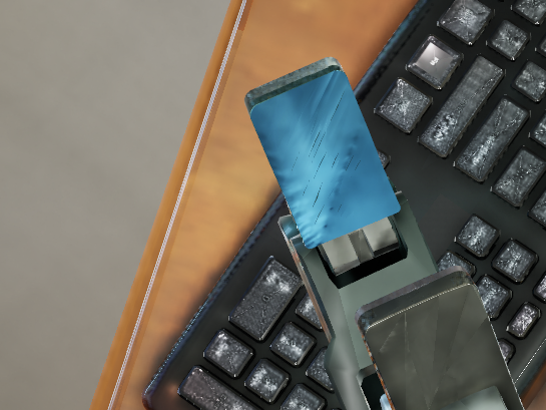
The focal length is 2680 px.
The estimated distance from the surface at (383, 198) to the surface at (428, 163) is 59.3 cm.
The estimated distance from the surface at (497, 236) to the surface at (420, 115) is 6.3 cm.
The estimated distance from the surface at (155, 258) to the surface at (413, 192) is 11.8 cm.
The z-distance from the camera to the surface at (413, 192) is 115.6 cm.
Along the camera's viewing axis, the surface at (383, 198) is 56.6 cm out.
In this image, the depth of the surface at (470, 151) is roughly 115.3 cm.
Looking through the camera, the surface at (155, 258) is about 117.7 cm away.
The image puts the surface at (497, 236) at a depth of 114.5 cm.
